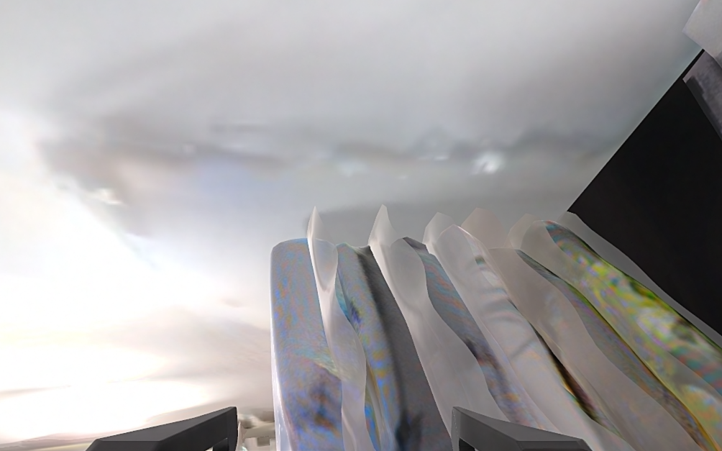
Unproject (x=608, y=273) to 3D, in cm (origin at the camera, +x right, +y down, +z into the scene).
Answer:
(14.8, 2.9, 31.2)

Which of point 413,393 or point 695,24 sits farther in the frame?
point 695,24

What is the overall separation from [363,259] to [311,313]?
0.193ft

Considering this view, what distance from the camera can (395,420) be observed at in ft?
0.766

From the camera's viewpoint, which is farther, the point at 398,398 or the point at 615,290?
the point at 615,290

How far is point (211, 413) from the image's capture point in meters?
0.181

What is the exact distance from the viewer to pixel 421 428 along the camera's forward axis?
0.736 ft

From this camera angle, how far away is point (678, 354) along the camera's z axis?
0.255 metres

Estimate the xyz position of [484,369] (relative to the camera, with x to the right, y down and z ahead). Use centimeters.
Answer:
(6.0, 7.0, 25.0)

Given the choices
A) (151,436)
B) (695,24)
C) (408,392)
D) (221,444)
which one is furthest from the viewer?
(695,24)

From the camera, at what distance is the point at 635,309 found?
286 mm

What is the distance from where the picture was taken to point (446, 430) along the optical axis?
0.222 m

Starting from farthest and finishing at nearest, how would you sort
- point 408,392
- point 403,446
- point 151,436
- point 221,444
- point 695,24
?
point 695,24, point 408,392, point 403,446, point 221,444, point 151,436

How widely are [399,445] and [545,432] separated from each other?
0.315ft

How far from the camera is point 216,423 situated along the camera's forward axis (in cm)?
17.5

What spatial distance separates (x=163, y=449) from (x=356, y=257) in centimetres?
21.2

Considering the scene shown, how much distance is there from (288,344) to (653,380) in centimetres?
17.8

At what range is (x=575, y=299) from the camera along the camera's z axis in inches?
11.44

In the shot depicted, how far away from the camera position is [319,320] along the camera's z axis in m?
0.291

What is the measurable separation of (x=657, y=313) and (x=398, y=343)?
14.0cm

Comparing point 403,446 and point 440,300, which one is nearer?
point 403,446

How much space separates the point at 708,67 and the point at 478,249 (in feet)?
0.523

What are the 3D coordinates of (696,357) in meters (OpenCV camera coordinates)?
(0.160, 0.064, 0.248)
